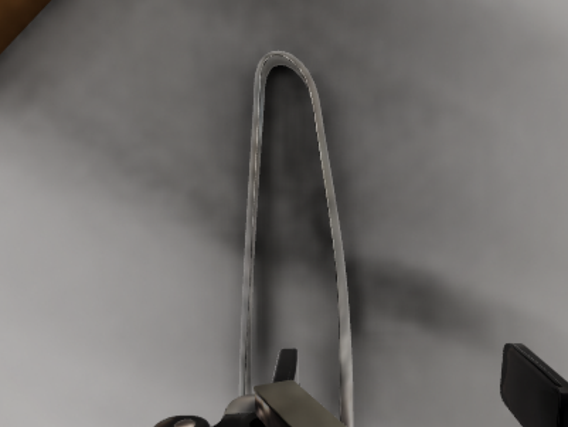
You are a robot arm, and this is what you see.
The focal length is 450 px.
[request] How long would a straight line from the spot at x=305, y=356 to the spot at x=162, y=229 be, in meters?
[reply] About 0.098 meters, straight-line.
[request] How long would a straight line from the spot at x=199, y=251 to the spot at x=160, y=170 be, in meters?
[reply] About 0.043 meters, straight-line.
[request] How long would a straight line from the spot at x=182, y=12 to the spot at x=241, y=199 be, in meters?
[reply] About 0.088 meters, straight-line.
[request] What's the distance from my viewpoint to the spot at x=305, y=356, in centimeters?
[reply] 23.0 centimeters from the camera.
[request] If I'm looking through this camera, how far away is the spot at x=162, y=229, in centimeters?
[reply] Somewhere near 22.8 centimeters.
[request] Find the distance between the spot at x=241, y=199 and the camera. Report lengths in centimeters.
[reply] It's roughly 22.3 centimeters from the lens.
